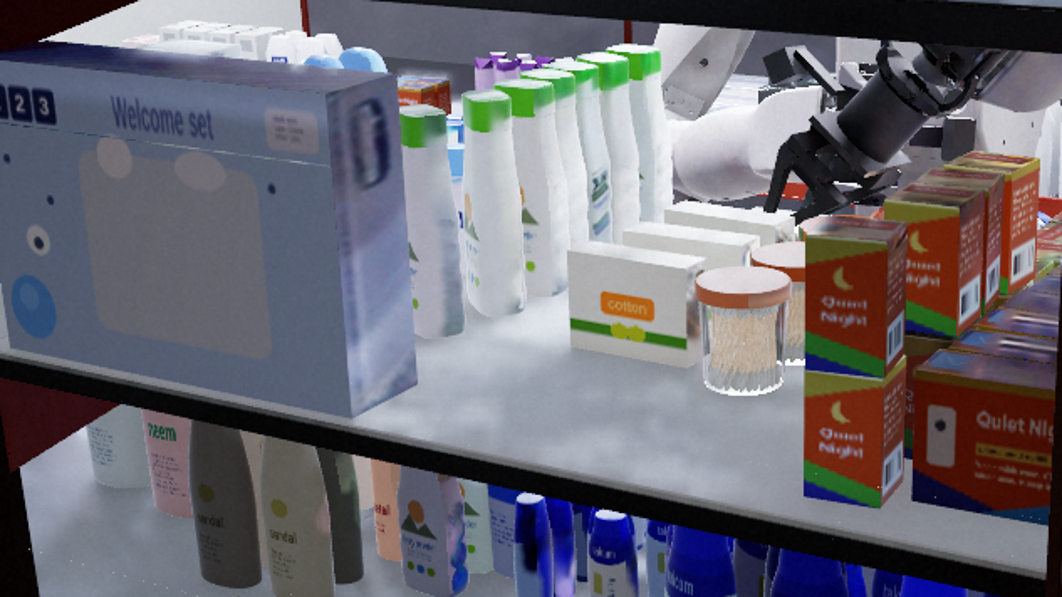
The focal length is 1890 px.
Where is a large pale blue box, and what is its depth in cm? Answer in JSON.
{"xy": [292, 265], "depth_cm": 128.2}
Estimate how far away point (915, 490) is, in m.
1.142
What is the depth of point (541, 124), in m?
1.504
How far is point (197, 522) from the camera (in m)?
1.786
